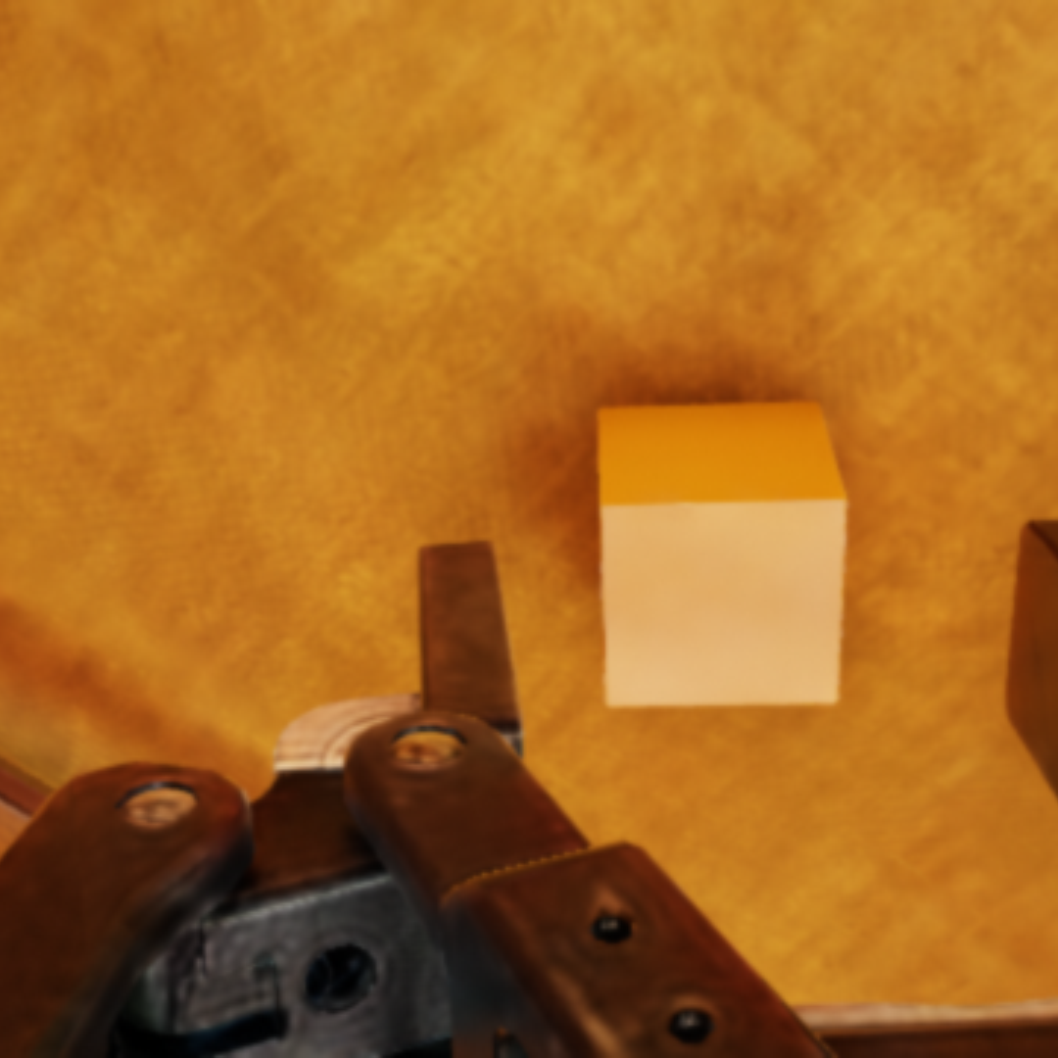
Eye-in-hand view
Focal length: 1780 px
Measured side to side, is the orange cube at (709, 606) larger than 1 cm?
Yes
